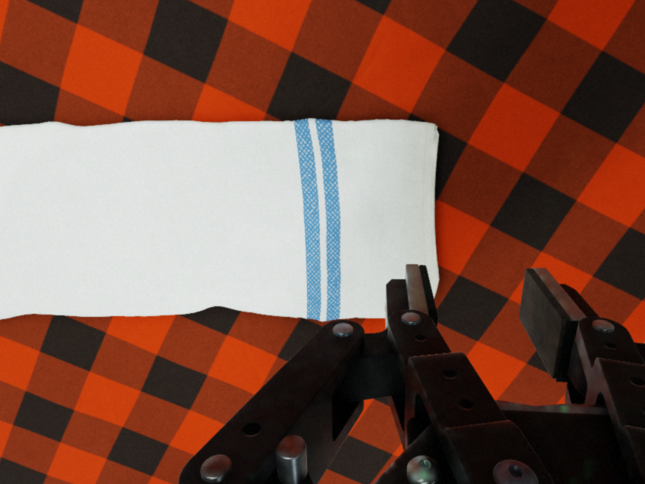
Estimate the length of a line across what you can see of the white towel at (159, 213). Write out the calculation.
True span: about 13.7 cm
Opposite edges: (159, 121), (159, 315)
Span in pixels = 315 - 121 = 194 px
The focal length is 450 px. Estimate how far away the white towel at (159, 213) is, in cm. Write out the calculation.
Distance from the camera = focal length * true span / span in pixels = 450 * 13.7 / 194 = 31.8 cm
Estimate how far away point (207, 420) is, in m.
0.357
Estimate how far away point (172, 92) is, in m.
0.275
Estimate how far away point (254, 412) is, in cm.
8.9
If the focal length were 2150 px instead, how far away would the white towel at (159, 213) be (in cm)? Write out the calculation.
Distance from the camera = focal length * true span / span in pixels = 2150 * 13.7 / 194 = 151.8 cm
